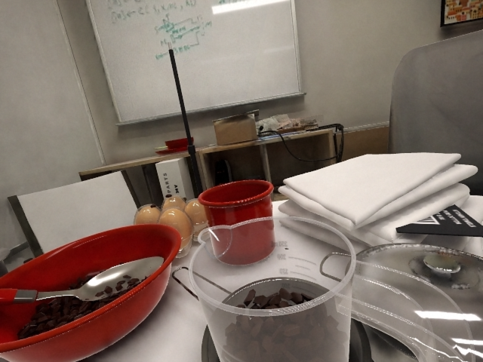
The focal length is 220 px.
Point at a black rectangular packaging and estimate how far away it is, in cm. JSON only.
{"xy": [460, 219], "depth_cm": 19.9}
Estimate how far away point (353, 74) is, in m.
1.375
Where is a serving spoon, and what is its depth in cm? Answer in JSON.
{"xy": [139, 273], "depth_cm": 23.1}
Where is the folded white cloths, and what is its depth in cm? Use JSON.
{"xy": [377, 184], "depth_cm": 23.8}
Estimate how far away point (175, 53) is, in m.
1.343
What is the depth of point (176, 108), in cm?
141.5
